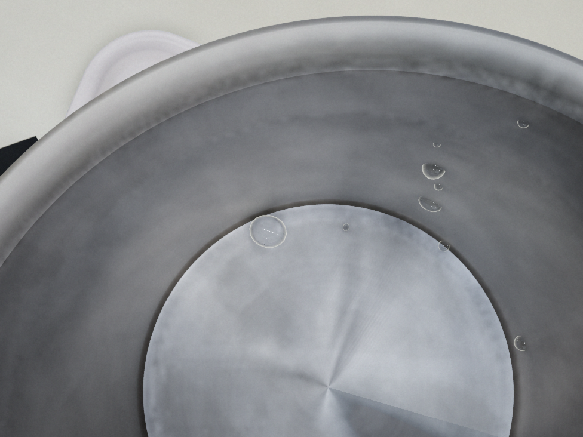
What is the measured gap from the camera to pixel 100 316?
9.6 cm

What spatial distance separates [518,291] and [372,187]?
26mm

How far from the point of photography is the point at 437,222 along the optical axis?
0.117 metres

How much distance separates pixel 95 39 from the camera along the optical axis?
1.126 ft

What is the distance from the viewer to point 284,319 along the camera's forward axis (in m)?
0.124

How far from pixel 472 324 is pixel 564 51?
0.257 metres

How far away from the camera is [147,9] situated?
34.5cm

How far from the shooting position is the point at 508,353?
0.122m

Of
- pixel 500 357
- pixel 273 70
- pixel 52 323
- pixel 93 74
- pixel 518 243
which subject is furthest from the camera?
pixel 93 74

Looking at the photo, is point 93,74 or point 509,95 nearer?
point 509,95

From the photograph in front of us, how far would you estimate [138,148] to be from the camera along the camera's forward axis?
0.060m

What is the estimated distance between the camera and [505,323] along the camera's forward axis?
12.1 cm

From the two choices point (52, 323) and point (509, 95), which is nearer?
point (509, 95)

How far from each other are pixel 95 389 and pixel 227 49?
0.062 metres

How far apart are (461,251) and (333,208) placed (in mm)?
21

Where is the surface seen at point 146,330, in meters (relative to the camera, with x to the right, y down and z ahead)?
(-0.022, 0.017, 0.120)

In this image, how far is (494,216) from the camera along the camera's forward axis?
98 millimetres

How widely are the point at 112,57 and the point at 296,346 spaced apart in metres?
0.247

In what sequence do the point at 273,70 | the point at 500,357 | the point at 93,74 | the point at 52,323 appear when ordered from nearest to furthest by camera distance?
the point at 273,70 < the point at 52,323 < the point at 500,357 < the point at 93,74

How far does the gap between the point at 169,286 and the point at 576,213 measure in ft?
0.218

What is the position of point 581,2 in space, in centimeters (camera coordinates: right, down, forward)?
(13.0, -9.7, 34.6)

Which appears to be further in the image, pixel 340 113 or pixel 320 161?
pixel 320 161

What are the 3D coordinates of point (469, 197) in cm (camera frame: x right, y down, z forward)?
(2.2, -0.3, 9.7)
